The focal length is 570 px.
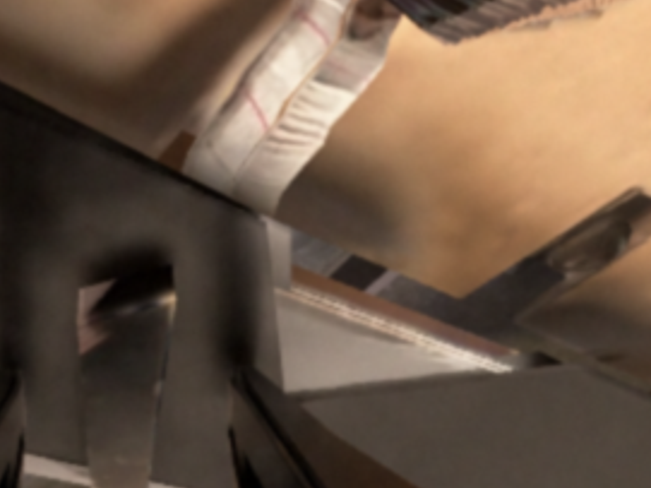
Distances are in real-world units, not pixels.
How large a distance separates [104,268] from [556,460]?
13.8 centimetres

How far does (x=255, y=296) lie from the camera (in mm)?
101

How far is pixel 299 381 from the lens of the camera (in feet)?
0.433

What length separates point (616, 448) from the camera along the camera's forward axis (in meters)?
0.183

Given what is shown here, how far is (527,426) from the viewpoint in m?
0.164

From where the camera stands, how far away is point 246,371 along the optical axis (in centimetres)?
11.4

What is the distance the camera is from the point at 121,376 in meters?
0.098

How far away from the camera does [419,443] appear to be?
0.162m

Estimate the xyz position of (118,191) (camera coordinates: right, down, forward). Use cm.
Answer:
(-2.9, -0.7, 7.4)

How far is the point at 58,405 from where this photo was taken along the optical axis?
0.115 m

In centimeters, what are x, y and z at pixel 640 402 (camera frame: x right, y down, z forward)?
(5.9, 3.1, 16.3)

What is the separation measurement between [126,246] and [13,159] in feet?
0.077

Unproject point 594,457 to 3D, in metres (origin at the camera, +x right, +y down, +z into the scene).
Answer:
(0.057, 0.050, 0.187)

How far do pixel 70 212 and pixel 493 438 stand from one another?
0.124m

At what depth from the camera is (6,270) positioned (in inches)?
3.17
